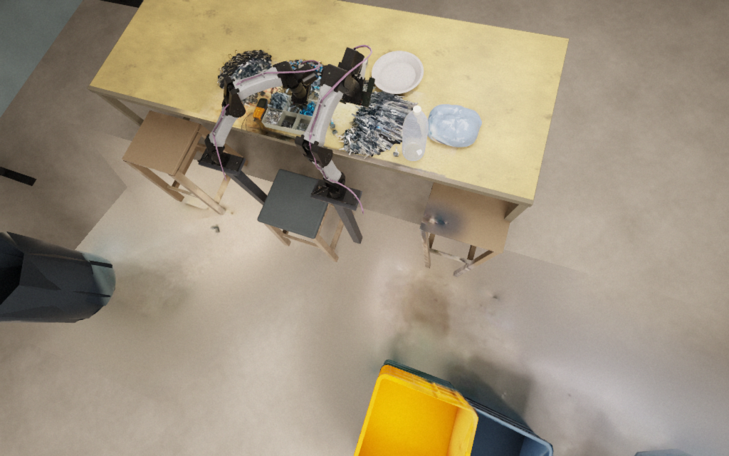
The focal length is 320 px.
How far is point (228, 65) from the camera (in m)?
1.736
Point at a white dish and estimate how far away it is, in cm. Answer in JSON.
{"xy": [394, 77], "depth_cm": 162.2}
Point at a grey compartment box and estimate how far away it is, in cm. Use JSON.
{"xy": [285, 116], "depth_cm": 162.2}
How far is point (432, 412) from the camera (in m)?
1.670
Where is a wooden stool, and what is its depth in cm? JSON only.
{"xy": [455, 218], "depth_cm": 165.9}
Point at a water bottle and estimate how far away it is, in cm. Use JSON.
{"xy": [414, 128], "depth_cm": 124.5}
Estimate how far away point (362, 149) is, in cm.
151.2
